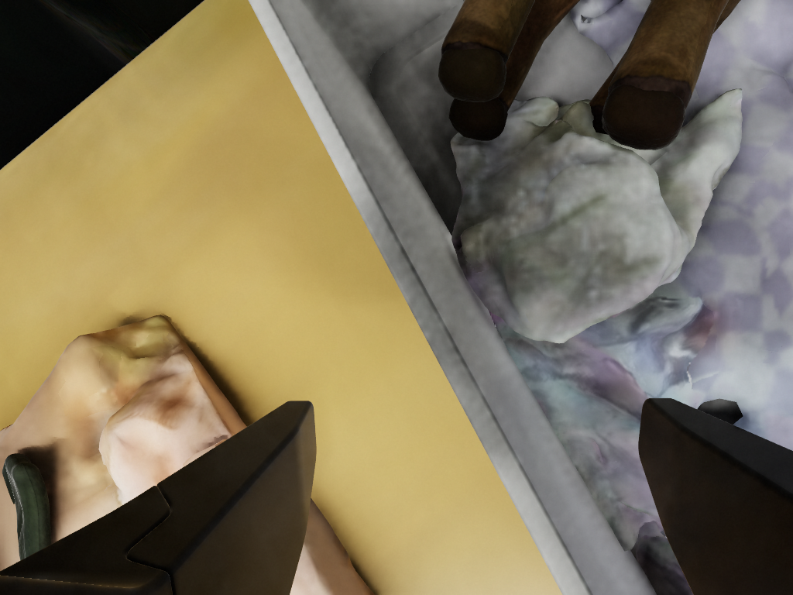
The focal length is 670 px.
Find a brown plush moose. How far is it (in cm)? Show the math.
Pixel: (651, 59)
Edge pixels: (628, 47), (697, 80)
Apparent size = √((697 - 628)² + (80 - 47)²) = 76 px
True size ≈ 2.7 cm
Distance = focal length × true size / apparent size = 670 × 2.7 / 76 = 23.8 cm
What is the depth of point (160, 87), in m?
0.39
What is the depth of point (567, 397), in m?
0.26
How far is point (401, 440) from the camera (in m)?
0.32
